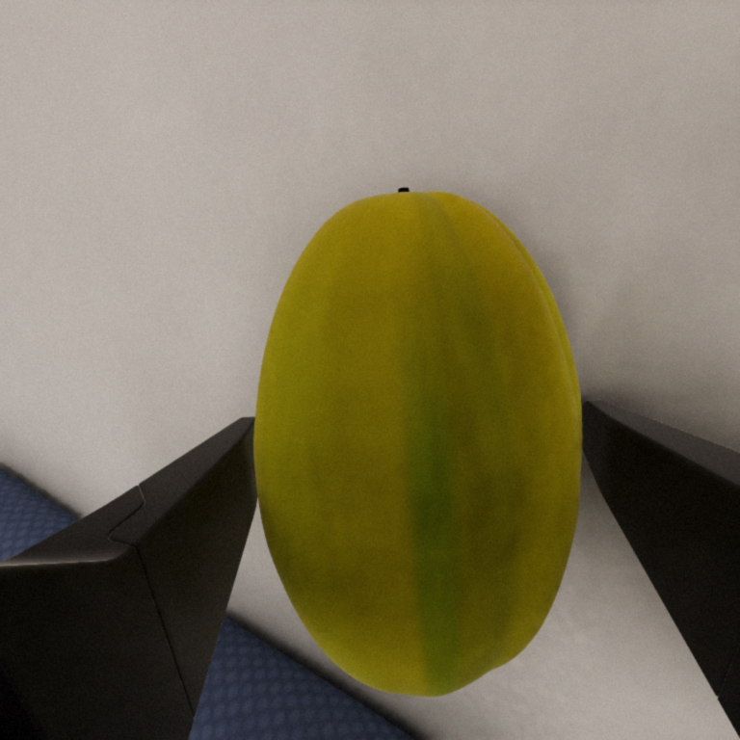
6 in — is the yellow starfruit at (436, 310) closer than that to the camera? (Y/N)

Y

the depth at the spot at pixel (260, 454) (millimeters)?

I'd estimate 80 mm.

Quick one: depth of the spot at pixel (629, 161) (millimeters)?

It's about 101 mm away.

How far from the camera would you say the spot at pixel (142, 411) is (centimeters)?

20.0 cm or so.

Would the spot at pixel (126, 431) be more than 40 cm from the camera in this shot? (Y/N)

N

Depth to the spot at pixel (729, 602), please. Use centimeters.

I'd estimate 7.3 cm.

